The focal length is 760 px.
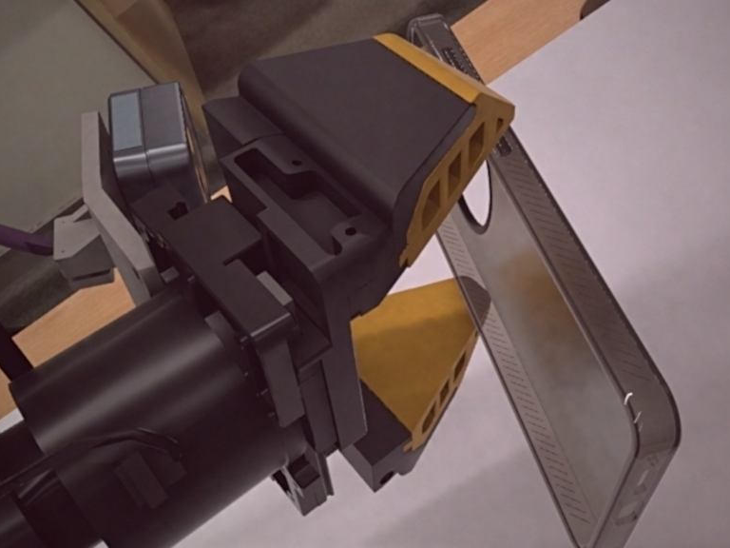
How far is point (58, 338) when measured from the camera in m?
0.601

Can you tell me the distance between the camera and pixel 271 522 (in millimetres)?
404

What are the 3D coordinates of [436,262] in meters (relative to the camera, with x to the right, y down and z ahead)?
(0.041, -0.007, 0.440)

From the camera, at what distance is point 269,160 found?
0.170m

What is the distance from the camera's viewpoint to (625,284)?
37.9 cm

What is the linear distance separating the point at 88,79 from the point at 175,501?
1.454m

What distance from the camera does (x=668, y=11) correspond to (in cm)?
45.4

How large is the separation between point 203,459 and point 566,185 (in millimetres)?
306

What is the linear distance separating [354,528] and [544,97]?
27.5 cm

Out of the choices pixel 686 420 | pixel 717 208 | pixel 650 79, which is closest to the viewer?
pixel 686 420

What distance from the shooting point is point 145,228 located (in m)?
0.181

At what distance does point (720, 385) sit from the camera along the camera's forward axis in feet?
1.098

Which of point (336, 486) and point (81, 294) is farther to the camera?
point (81, 294)

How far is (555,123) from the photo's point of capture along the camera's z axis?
0.451 m

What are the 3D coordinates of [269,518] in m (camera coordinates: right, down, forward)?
(-0.051, 0.131, 0.406)

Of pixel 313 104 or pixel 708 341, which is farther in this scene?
pixel 708 341

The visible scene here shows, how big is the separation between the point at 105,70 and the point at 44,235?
43.6 centimetres

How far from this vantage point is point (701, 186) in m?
0.387

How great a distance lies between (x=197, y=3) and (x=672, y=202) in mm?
1856

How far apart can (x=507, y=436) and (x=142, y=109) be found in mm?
231

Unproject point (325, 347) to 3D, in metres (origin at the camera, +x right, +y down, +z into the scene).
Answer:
(-0.009, 0.016, 0.164)

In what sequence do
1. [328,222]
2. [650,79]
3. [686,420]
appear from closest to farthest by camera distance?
[328,222] → [686,420] → [650,79]

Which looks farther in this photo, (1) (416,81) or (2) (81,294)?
(2) (81,294)
